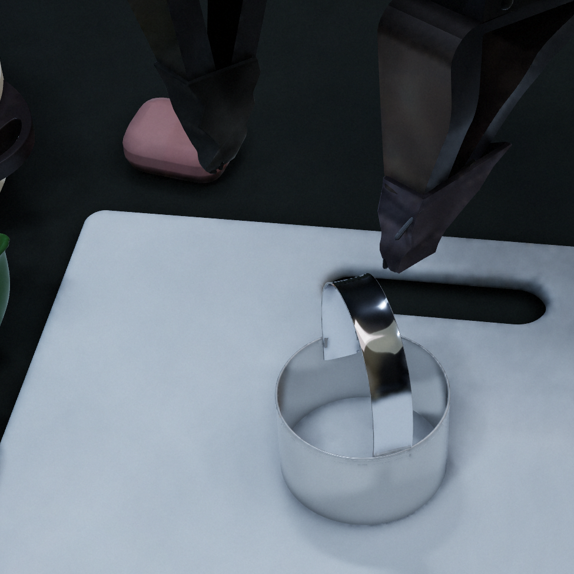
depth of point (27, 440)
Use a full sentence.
The range from the camera to point (27, 440) is 0.544 m.

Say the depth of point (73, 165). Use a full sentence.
The distance from the camera to point (73, 165) comes out to 0.662 m.

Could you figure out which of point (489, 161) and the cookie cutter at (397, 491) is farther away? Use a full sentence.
Comparing how far point (489, 161) and the cookie cutter at (397, 491) are from the camera, the farther is the cookie cutter at (397, 491).

